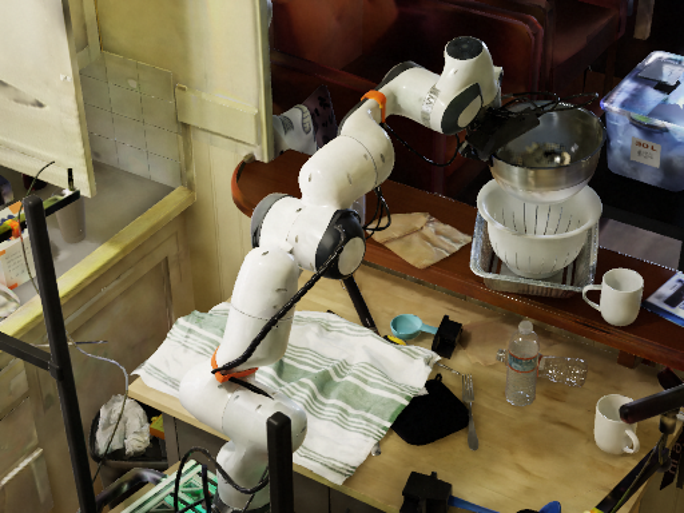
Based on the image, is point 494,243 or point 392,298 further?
point 392,298

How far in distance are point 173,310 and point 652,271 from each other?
1.380 m

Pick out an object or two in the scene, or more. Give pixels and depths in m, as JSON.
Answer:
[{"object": "translucent plastic container", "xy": [640, 150], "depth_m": 4.236}, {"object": "white mug", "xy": [616, 310], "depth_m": 2.676}, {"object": "brown crumpled paper", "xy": [417, 234], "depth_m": 2.993}]

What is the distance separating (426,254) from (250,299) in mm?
826

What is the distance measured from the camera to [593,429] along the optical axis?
8.836 ft

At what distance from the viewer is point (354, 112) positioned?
236.0 cm

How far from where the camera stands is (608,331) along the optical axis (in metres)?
2.709

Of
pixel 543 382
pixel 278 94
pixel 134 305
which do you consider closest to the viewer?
pixel 543 382

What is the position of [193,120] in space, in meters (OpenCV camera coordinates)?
(-0.376, -0.343, 3.308)

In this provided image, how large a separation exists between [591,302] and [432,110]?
59.9 centimetres

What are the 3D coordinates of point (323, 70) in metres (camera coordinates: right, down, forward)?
(-0.061, -0.627, 4.403)

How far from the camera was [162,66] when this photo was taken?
328.8 cm

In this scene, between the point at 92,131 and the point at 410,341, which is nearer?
the point at 410,341

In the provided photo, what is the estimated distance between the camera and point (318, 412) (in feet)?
9.002

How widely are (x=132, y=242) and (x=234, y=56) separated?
0.535m

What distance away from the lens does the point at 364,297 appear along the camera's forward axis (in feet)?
10.069

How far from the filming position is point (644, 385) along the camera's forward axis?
2802 millimetres

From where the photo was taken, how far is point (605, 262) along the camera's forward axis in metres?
2.898
